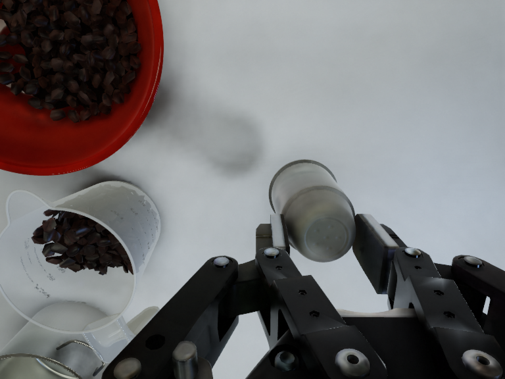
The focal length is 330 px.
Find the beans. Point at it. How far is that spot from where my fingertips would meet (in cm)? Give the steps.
Where the fingertips would meet: pixel (317, 230), depth ≈ 16.7 cm
Beans: pixel (42, 65), depth ≈ 22.7 cm
Forward = object depth - fingertip depth = 22.7 - 16.7 = 6.0 cm
Right of the fingertips ≈ -17.9 cm
Down from the fingertips ≈ -10.7 cm
Total distance = √(forward² + right² + down²) = √(6.0² + (-17.9)² + (-10.7)²) = 21.7 cm
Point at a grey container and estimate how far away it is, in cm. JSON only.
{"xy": [323, 202], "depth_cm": 14.9}
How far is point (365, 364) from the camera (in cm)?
6.4
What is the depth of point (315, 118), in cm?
25.3
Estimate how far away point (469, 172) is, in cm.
26.7
